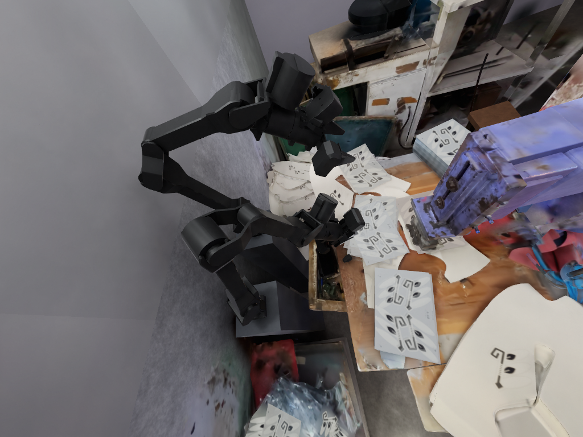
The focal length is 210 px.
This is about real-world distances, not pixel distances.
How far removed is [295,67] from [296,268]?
2.823ft

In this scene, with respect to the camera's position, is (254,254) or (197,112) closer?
(197,112)

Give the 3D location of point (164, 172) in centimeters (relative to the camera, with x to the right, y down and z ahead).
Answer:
(-27.6, -10.1, 45.1)

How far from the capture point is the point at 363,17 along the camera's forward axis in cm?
132.7

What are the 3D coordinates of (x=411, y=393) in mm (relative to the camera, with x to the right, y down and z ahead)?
(694, 1008, 1192)

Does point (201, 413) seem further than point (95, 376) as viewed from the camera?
Yes

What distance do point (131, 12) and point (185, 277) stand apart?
77.5 cm

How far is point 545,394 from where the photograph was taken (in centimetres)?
43.1

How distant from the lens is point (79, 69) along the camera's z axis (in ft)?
1.406

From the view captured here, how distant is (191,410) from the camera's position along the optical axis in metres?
0.545

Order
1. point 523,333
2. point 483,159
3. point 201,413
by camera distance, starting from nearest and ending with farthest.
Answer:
point 483,159 → point 523,333 → point 201,413

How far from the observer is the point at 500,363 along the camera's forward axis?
0.466 meters

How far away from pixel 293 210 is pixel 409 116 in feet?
3.889

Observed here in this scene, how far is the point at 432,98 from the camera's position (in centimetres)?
173.5

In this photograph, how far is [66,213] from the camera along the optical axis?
0.364 m

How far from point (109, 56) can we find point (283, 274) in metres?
0.986

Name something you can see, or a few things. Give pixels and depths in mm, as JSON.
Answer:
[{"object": "light grey patterned sheet", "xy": [396, 330], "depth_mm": 523}]

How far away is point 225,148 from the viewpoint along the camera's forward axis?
0.996 metres
